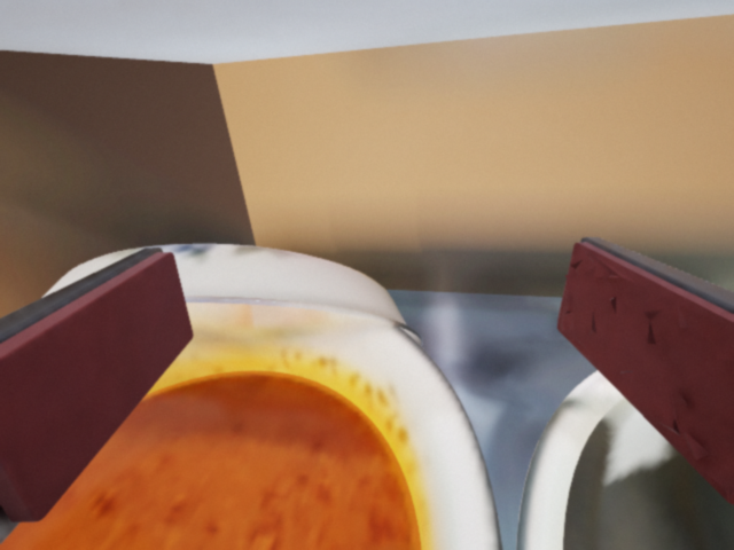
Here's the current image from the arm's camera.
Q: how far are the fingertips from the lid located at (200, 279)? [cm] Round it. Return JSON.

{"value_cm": 8}

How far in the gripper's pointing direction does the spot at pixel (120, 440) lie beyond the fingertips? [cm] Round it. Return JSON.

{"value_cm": 6}

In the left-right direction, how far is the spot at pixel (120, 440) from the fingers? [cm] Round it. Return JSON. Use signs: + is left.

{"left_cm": 12}

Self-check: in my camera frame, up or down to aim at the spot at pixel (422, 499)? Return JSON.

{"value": "down"}

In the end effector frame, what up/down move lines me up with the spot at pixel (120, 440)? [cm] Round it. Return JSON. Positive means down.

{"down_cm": 11}

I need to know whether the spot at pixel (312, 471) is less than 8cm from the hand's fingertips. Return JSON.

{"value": false}

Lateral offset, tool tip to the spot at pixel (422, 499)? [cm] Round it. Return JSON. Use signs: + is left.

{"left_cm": -2}

